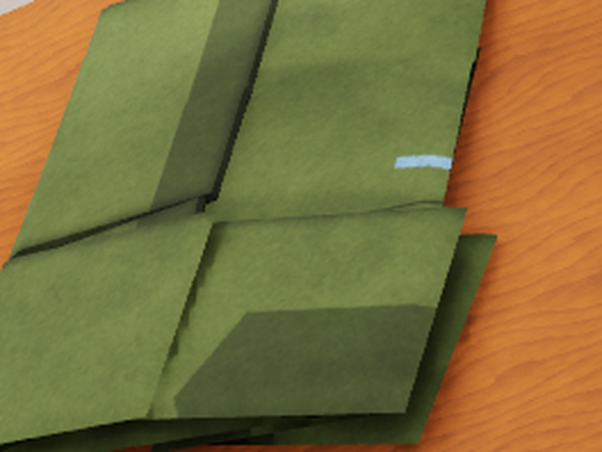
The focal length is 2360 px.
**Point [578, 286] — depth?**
Around 26.5 inches.

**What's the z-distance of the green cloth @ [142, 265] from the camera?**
Looks like 28.4 inches.

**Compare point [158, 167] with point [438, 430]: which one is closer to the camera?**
Point [438, 430] is in front.

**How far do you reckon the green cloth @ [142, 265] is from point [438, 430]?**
Around 4.7 inches.

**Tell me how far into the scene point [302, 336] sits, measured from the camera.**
26.7 inches from the camera.

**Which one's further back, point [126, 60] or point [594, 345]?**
The farther one is point [126, 60].

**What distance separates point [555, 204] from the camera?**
Roughly 27.7 inches from the viewpoint.

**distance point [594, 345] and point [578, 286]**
About 1.0 inches apart.

